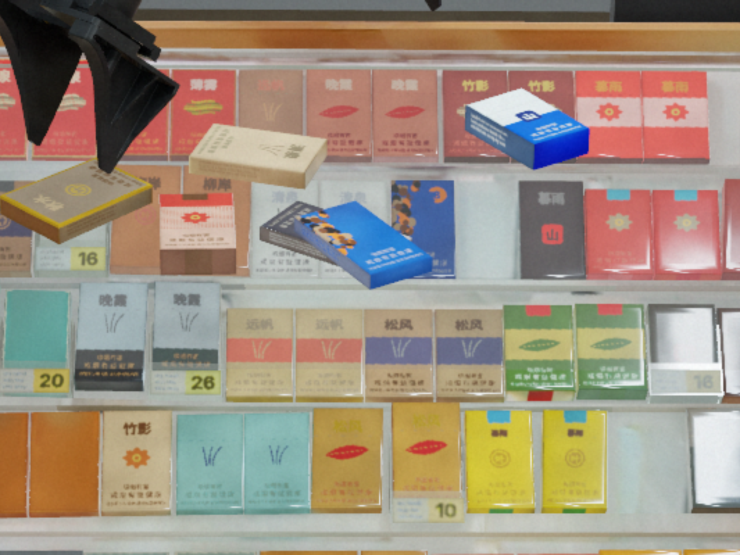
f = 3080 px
The yellow cigarette pack located at 583,476 has a depth from the camera of 8 ft.
The image puts the orange cigarette pack located at 67,448 at a depth of 8 ft.
The gold edged cigarette pack located at 111,199 is at a depth of 7 ft.
As the crow flies, the orange cigarette pack located at 67,448 to the gold edged cigarette pack located at 111,199 is 1 ft.
